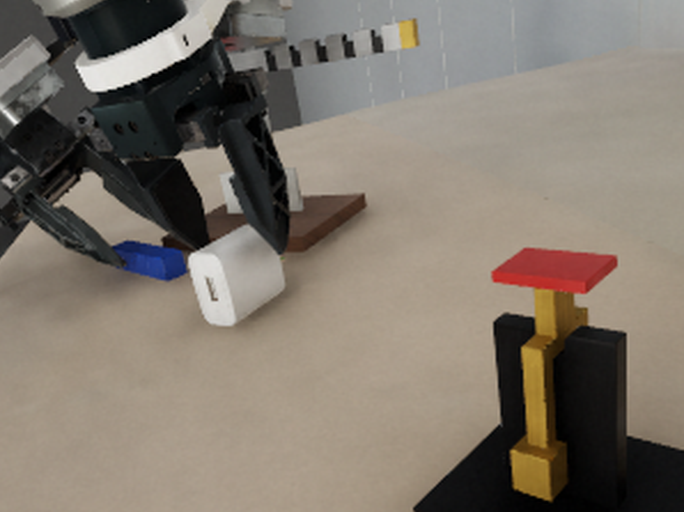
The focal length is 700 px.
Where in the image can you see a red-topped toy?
(561, 313)

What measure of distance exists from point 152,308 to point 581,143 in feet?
1.227

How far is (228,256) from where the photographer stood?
13.61 inches

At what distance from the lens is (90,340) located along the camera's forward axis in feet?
1.211

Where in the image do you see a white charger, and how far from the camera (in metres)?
(223, 278), 0.343 metres

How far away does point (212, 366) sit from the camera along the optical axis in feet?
1.036

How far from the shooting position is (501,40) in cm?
155.0

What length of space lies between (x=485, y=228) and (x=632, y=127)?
25.1 cm

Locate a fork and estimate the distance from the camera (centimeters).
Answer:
[157,260], 43.8 centimeters

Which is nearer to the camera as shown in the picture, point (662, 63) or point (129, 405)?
point (129, 405)

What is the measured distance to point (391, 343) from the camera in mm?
309

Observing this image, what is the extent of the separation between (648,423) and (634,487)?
0.054 meters

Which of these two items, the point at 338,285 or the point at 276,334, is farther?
the point at 338,285

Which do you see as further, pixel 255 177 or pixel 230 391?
pixel 255 177

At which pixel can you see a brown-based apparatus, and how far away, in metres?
(405, 33), 0.399 metres

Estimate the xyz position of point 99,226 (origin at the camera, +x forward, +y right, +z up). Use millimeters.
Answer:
(623, -220, 27)

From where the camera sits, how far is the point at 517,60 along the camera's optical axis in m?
1.496

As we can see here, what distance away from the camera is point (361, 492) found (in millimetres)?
215

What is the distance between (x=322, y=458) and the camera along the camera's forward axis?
0.235 meters

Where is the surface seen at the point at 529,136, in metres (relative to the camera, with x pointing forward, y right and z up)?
(0.647, 0.162, 0.102)

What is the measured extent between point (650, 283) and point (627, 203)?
11.5cm
